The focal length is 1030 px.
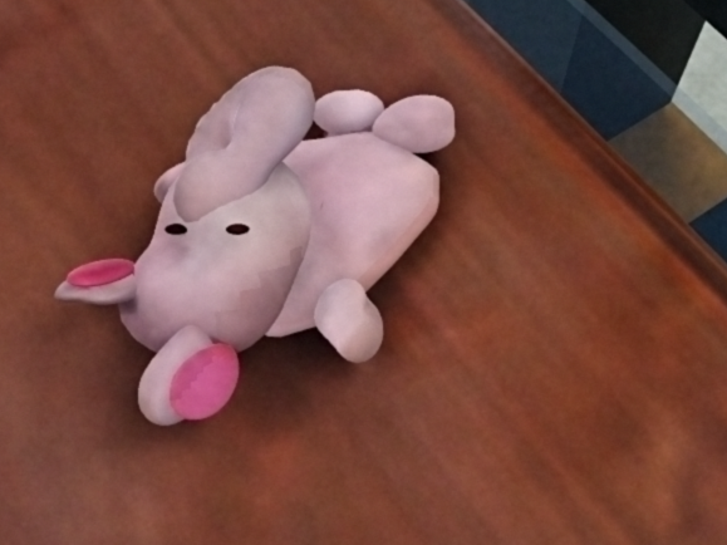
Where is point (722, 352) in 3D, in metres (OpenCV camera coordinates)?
(0.067, 0.015, 0.193)

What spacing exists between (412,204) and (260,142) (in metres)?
0.039

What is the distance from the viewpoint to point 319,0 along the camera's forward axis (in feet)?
0.773

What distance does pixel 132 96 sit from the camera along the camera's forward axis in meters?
0.221

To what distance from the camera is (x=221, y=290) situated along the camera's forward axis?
0.558ft

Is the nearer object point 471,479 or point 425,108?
point 471,479

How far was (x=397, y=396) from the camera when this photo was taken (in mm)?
188

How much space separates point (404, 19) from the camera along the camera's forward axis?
23.3 cm

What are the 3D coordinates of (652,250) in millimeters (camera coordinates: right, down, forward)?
(57, -4, 204)

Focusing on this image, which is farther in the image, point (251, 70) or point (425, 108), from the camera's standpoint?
point (251, 70)

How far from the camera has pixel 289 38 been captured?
23.0 centimetres

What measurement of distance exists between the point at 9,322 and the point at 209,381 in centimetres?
5.1

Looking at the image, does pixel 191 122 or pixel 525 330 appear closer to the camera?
pixel 525 330

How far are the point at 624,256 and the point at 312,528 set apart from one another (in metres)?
0.081

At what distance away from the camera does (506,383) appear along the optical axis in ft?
0.622

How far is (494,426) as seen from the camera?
7.30 inches

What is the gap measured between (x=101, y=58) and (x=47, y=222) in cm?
4.3

